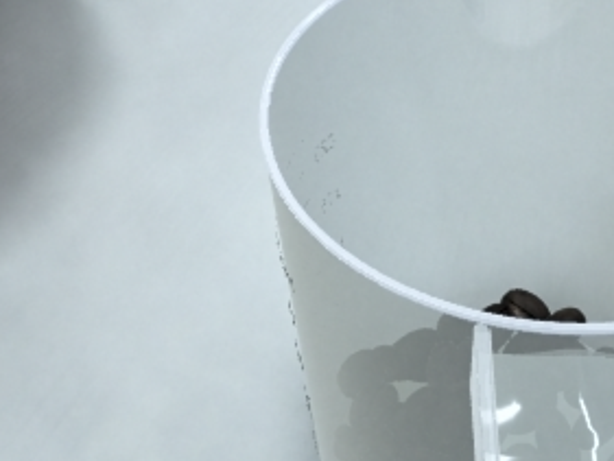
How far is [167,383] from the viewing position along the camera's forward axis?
27.4cm

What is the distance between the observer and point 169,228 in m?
0.304

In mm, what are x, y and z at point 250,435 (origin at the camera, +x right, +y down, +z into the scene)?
(-11, 38, 265)

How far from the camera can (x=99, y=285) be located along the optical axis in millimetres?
293

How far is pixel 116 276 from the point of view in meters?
0.294

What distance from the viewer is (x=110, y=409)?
270 mm

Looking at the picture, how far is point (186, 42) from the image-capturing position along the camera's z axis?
0.349m

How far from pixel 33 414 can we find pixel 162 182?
6.7 cm

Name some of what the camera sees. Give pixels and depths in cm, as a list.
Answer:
- translucent measuring cup (414, 223): 26.1 cm

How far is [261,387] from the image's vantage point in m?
0.273

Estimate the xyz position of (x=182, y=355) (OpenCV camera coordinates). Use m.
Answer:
(-0.025, 0.025, 0.279)

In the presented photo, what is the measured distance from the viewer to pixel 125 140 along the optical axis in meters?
0.324
